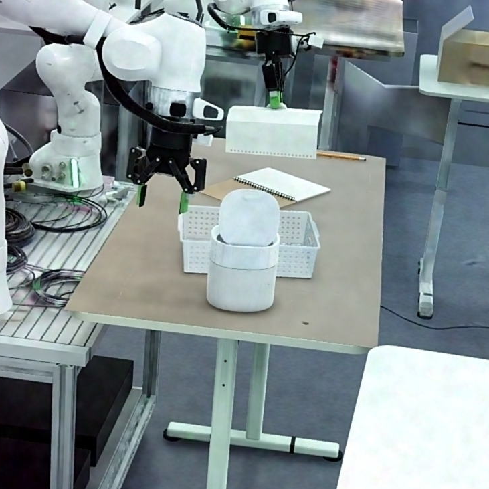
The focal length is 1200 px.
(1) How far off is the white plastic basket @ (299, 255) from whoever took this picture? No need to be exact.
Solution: about 2.5 meters
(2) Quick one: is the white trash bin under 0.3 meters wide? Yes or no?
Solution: yes
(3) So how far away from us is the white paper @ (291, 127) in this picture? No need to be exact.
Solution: about 2.7 meters
